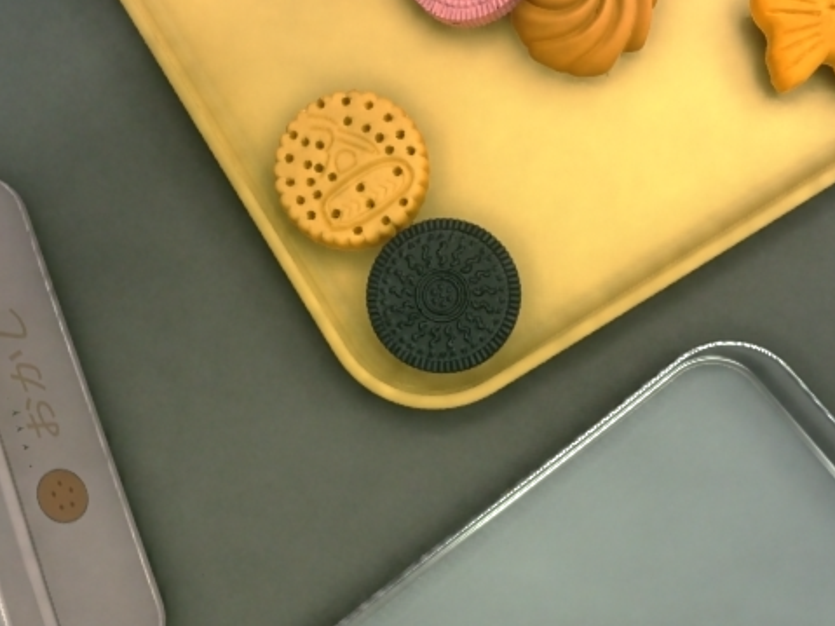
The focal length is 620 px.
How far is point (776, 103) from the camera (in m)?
0.185
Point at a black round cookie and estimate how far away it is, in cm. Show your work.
Position in the image: (466, 285)
Edges: (366, 295), (521, 295)
Span in the image = 521 - 366 = 155 px
Real span ≈ 4.6 cm
Depth = focal length * real span / span in the image = 620 * 4.6 / 155 = 18.4 cm
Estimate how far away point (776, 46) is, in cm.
17.6
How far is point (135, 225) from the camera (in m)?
0.211
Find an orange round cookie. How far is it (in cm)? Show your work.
Position in the image: (335, 180)
Edges: (352, 90), (352, 250)
Span in the image = 250 - 90 = 160 px
Real span ≈ 4.9 cm
Depth = focal length * real span / span in the image = 620 * 4.9 / 160 = 19.0 cm
